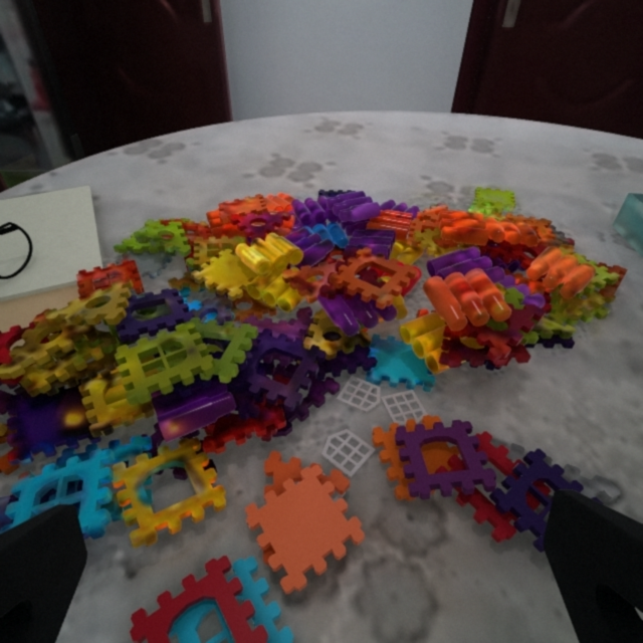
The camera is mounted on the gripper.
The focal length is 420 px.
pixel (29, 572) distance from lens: 6.5 cm
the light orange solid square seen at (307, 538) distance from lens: 20.3 cm
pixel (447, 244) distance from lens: 40.0 cm
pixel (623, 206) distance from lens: 46.9 cm
